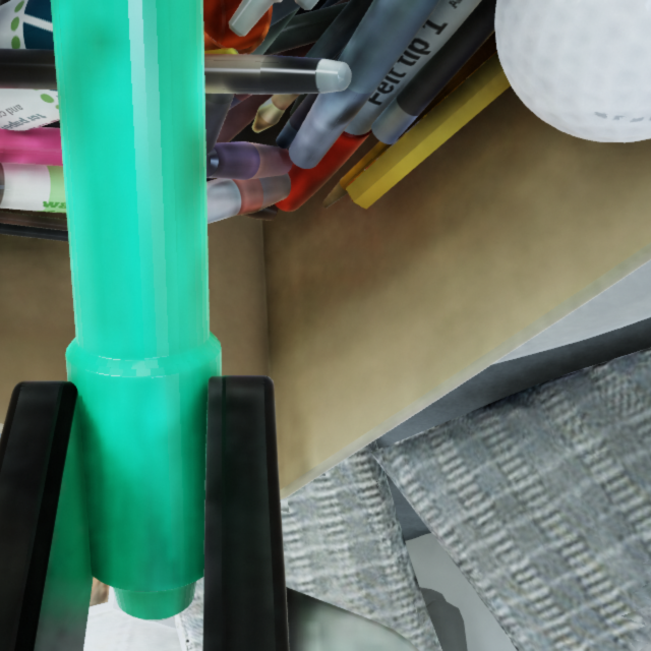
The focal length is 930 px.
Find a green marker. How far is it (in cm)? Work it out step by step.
Position in the image: (141, 187)
Edge pixels: (65, 185), (206, 180)
Span in the image = √((206 - 65)² + (185 - 180)²) = 141 px
Actual span ≈ 1.3 cm
Depth = focal length · actual span / span in the image = 930 · 1.3 / 141 = 8.6 cm
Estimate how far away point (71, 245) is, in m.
0.090
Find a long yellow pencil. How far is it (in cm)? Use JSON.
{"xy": [446, 121], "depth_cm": 20.1}
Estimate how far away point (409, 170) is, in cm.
21.2
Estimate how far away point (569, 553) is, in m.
1.098
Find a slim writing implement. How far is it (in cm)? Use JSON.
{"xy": [241, 69], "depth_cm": 15.8}
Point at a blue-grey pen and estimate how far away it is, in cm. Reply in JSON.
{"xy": [385, 18], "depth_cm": 17.8}
